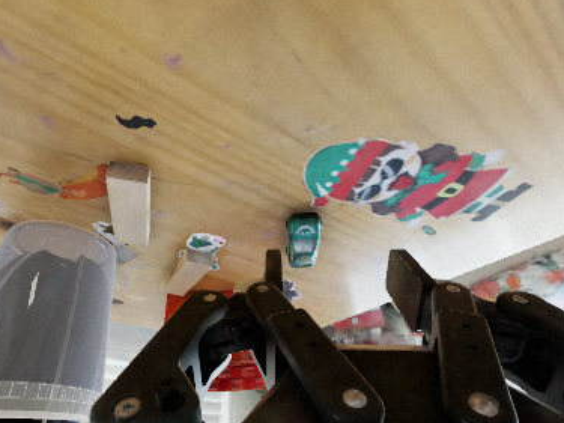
The wooden block located at <187, 277> lies ahead of the gripper tips, along the gripper axis, by 13.1 centimetres.
The gripper's remaining advance to be level with the long wooden block located at <130, 190> is 5.7 centimetres.
The axial distance from the jaws to the translucent plastic container located at <42, 292> is 4.1 centimetres.
Relative to the jaws, the side-to-side position of the translucent plastic container located at <42, 292> is 18.4 centimetres left.
To reach the wooden block located at <187, 277>, the hand has to go left.
Depth-wise, along the approach, the spot at pixel <3, 36> lies in front of the fingers by 1.7 centimetres.
In the tool frame, the up-or-down offset from the tool line to the long wooden block located at <130, 190> is 2.3 centimetres up.
Relative to the gripper, the long wooden block located at <130, 190> is on the left.
